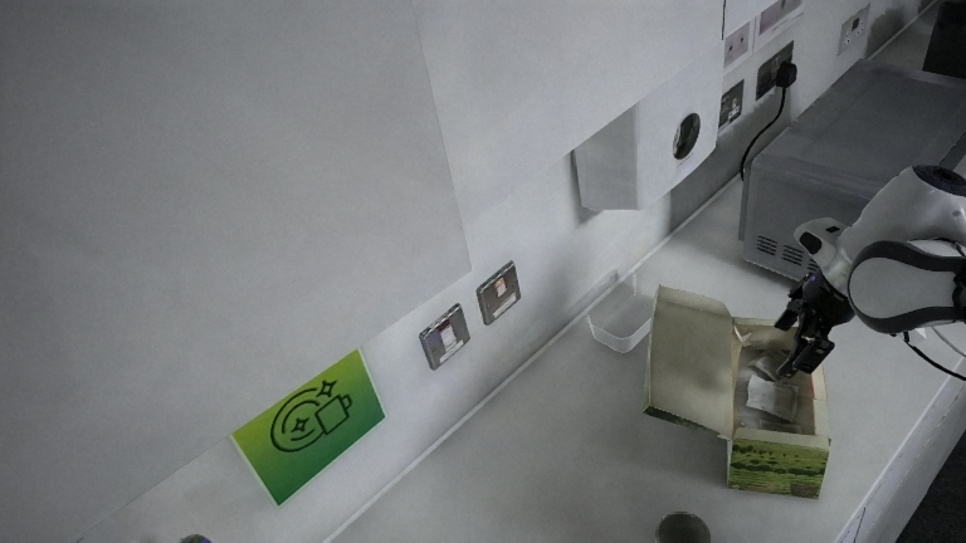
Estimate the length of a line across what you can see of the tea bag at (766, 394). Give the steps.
Actual size ≈ 7.7 cm
Opposite edges: (747, 388), (797, 404)
Size in pixels = √((797 - 747)² + (404 - 388)²) = 52 px
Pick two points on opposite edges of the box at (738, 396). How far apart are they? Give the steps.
Actual size ≈ 26.3 cm
Opposite edges: (728, 479), (748, 318)
Size in pixels = √((748 - 728)² + (479 - 318)²) = 162 px
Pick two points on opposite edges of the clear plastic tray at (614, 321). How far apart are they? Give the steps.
Actual size ≈ 18.0 cm
Opposite edges: (597, 340), (661, 276)
Size in pixels = √((661 - 597)² + (340 - 276)²) = 91 px
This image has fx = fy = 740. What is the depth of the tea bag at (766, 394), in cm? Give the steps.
Distance from the camera = focal length × actual size / size in pixels = 740 × 7.7 / 52 = 109.6 cm
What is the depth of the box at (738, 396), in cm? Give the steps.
Distance from the camera = focal length × actual size / size in pixels = 740 × 26.3 / 162 = 120.1 cm
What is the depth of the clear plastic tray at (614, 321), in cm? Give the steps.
Distance from the camera = focal length × actual size / size in pixels = 740 × 18.0 / 91 = 146.4 cm
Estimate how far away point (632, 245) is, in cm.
149.4
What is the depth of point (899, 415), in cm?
118.2
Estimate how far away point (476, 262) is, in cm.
116.4
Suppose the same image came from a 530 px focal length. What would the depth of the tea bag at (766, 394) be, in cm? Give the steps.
Distance from the camera = focal length × actual size / size in pixels = 530 × 7.7 / 52 = 78.5 cm
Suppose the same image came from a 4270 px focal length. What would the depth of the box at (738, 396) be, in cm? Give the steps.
Distance from the camera = focal length × actual size / size in pixels = 4270 × 26.3 / 162 = 693.2 cm
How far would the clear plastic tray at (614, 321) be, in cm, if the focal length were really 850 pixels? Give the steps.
Distance from the camera = focal length × actual size / size in pixels = 850 × 18.0 / 91 = 168.1 cm
